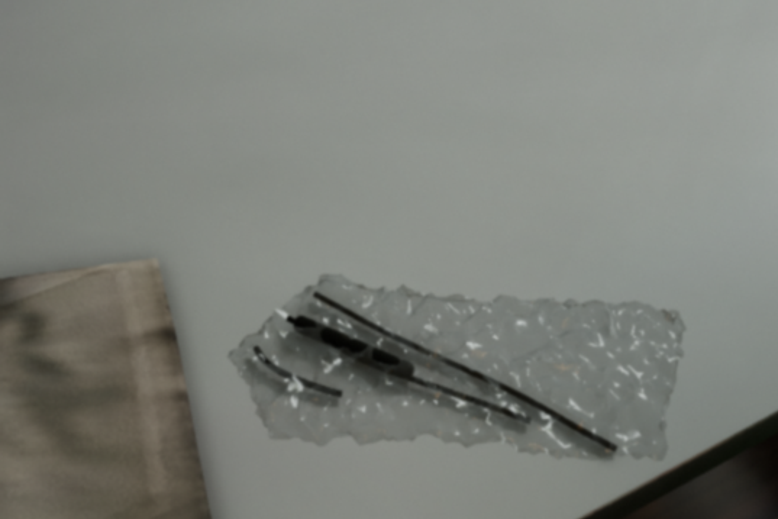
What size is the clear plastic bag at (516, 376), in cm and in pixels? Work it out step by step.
Real size ~ 19.2 cm
Endpoints: (228, 351), (673, 390)
Apparent size = sqrt((673 - 228)**2 + (390 - 351)**2) = 447 px
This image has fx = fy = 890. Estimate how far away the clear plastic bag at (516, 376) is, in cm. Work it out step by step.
Depth = focal length * real size / apparent size = 890 * 19.2 / 447 = 38.2 cm
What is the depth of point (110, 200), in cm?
43.5
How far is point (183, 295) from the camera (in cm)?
40.9
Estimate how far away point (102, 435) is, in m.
0.363
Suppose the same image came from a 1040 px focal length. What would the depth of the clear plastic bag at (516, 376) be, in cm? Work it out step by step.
Depth = focal length * real size / apparent size = 1040 * 19.2 / 447 = 44.7 cm
